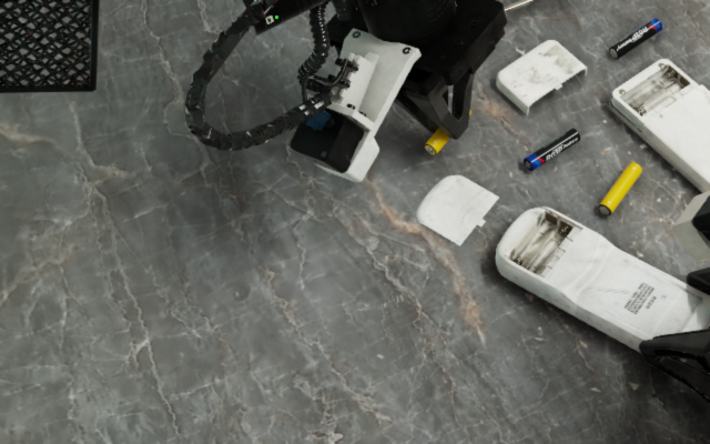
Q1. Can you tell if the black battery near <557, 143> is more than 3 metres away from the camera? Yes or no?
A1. no

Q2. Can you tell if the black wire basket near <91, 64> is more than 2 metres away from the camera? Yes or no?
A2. no

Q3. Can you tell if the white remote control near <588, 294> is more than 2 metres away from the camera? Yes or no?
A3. no

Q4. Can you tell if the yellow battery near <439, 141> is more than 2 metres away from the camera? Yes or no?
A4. no

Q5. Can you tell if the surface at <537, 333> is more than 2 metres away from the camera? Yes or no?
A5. no

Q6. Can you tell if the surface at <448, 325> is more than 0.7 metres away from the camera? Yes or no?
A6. yes

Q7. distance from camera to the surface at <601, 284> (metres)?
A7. 1.25 metres

